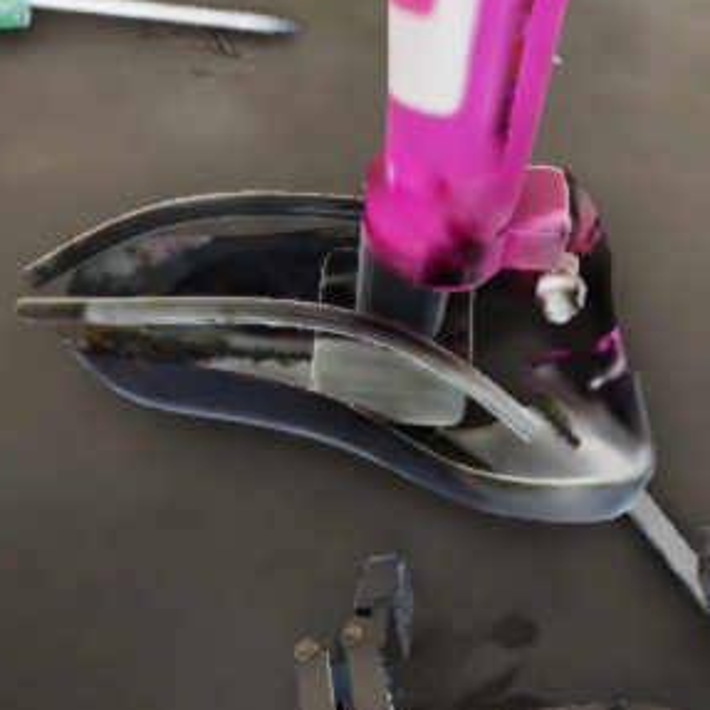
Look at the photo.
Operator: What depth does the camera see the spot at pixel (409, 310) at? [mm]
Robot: 176mm
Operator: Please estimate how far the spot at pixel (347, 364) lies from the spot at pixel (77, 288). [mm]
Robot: 85mm
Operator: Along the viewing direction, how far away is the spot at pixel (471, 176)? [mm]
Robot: 139mm
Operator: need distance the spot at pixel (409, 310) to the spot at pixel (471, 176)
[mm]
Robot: 44mm
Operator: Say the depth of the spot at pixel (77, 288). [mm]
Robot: 227mm
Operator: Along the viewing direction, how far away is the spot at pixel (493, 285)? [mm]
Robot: 234mm
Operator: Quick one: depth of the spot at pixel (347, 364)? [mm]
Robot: 191mm
